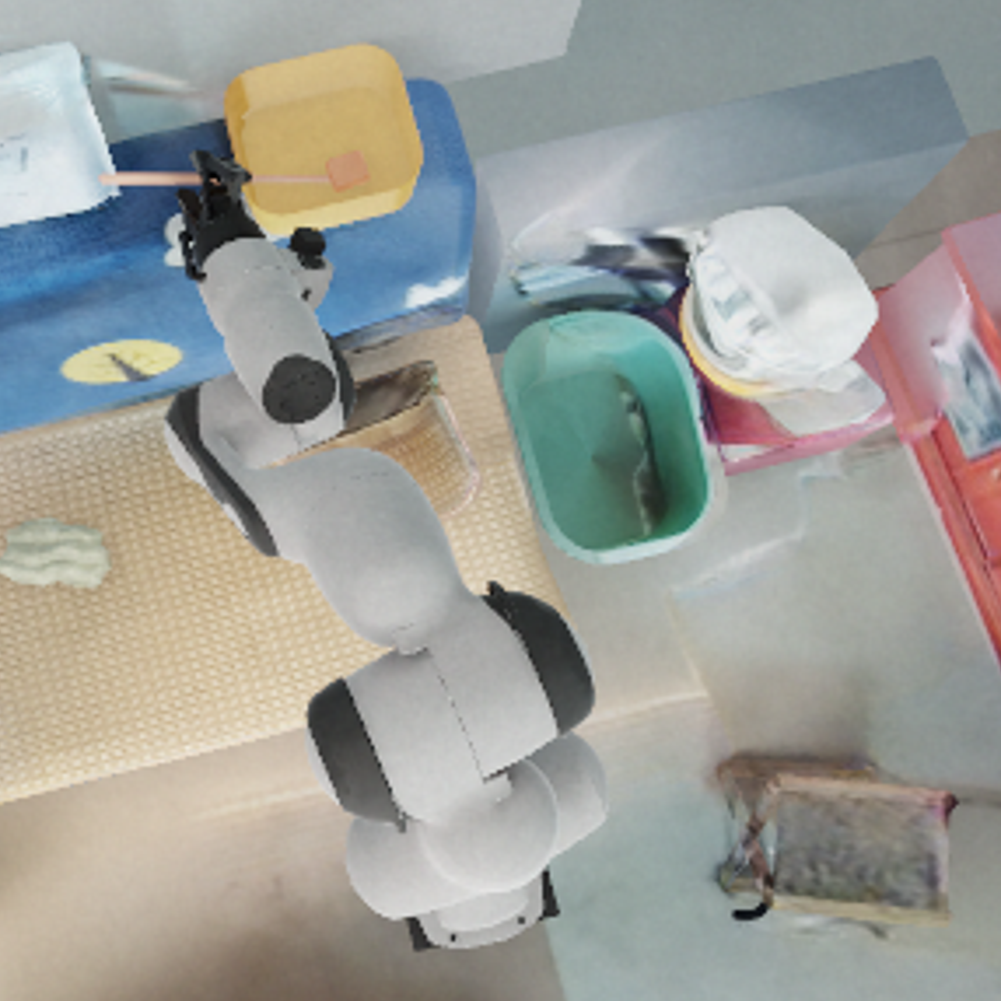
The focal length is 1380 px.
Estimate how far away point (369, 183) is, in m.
1.57
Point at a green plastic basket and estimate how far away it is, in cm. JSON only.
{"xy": [624, 428], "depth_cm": 227.7}
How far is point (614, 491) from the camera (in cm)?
224.8
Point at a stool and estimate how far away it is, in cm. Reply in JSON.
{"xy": [848, 873], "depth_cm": 189.9}
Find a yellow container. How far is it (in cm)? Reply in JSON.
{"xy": [292, 103], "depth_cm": 160.5}
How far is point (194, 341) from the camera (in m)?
1.78
